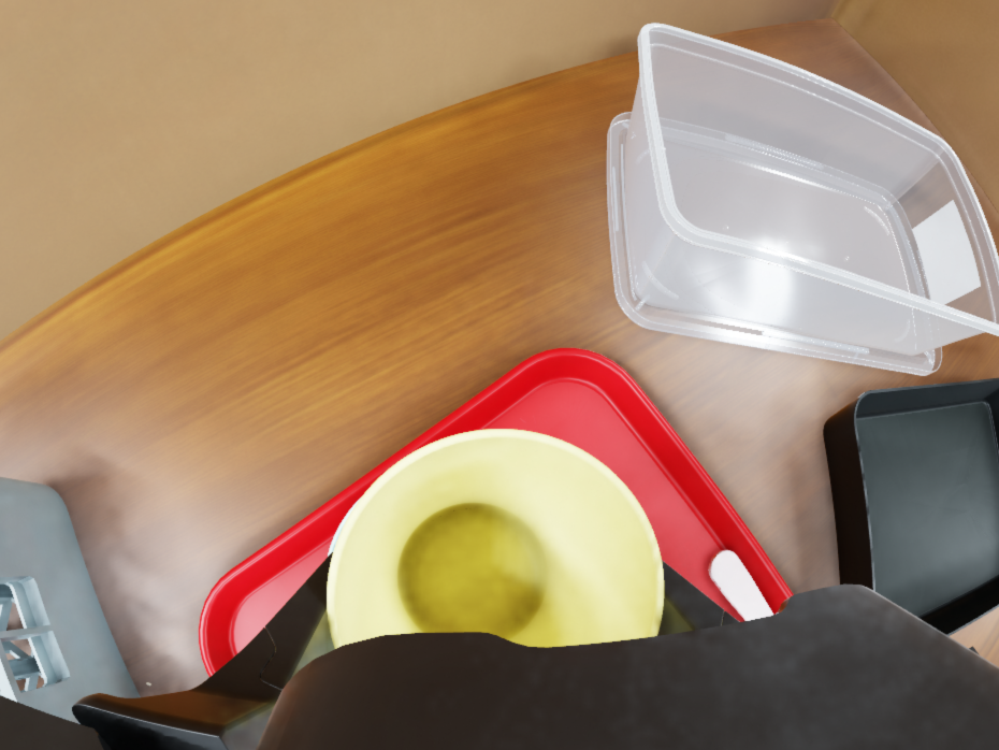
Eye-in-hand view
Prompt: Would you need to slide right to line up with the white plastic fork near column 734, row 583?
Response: yes

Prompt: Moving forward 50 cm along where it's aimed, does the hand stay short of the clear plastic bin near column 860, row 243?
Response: no

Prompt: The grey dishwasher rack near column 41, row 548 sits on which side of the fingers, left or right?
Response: Easy: left.

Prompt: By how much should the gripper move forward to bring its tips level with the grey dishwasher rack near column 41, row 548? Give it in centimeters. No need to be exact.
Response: I'd say 8 cm.

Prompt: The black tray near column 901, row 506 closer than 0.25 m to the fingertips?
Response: no

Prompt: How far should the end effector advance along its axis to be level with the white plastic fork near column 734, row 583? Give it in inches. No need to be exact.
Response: I'd say 4 in.

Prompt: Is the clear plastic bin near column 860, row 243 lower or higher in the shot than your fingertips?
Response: The clear plastic bin near column 860, row 243 is higher in the shot.

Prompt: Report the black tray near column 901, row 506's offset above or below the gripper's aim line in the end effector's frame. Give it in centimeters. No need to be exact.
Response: It's 11 cm down.

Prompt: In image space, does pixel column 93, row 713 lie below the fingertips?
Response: Yes.

